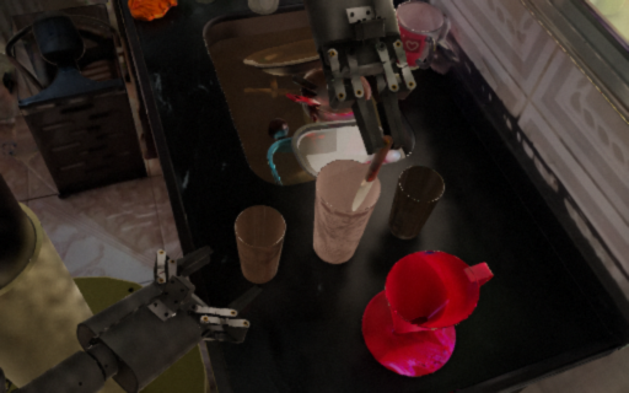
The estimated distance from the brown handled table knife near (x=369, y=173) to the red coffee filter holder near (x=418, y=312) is 0.226 m.
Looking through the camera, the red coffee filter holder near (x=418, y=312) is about 0.758 m away.
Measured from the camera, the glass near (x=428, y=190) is 0.826 m away.
